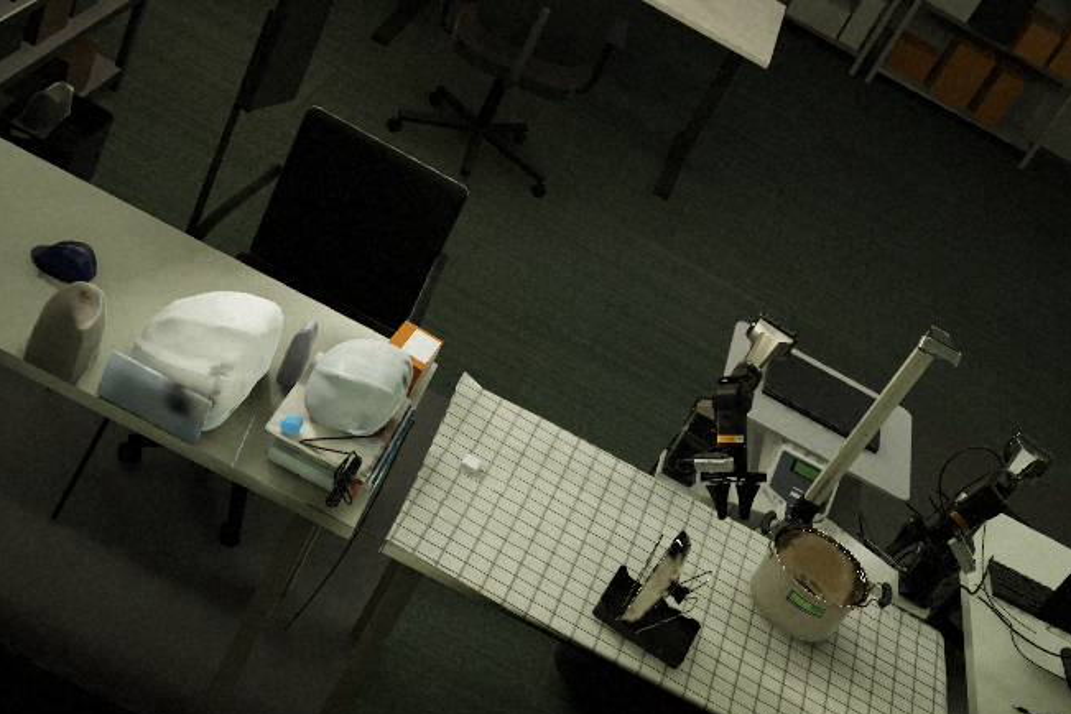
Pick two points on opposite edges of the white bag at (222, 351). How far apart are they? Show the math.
True size ≈ 21.6 cm
Edges: (174, 302), (254, 383)
Apparent size = √((254 − 174)² + (383 − 302)²) = 114 px
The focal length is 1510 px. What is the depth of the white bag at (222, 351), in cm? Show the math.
Distance from the camera = focal length × true size / apparent size = 1510 × 21.6 / 114 = 286.1 cm
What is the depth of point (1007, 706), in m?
3.245
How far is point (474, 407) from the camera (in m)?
3.206
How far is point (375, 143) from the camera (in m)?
3.605
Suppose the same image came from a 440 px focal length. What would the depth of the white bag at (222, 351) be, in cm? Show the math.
Distance from the camera = focal length × true size / apparent size = 440 × 21.6 / 114 = 83.4 cm
